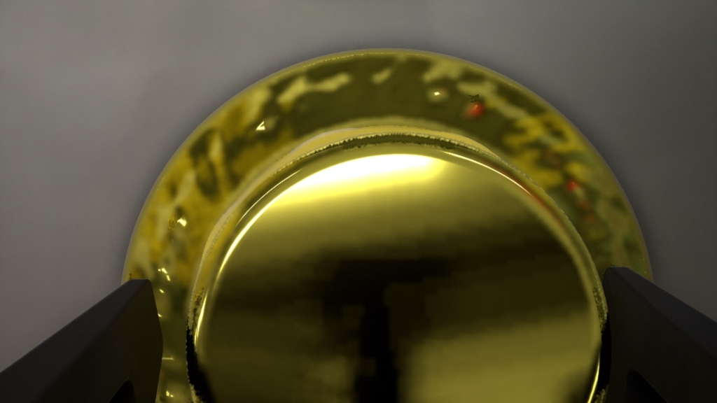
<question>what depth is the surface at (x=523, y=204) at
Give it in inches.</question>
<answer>3.4 inches.</answer>
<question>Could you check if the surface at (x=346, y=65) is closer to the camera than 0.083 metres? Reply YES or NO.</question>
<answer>NO.</answer>
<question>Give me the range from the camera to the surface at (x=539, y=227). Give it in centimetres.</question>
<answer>8.5 centimetres.</answer>
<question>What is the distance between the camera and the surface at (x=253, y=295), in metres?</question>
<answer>0.085 metres.</answer>
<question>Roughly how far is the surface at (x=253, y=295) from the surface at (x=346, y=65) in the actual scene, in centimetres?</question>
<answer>7.2 centimetres.</answer>
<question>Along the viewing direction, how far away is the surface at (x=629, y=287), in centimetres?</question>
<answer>9.6 centimetres.</answer>
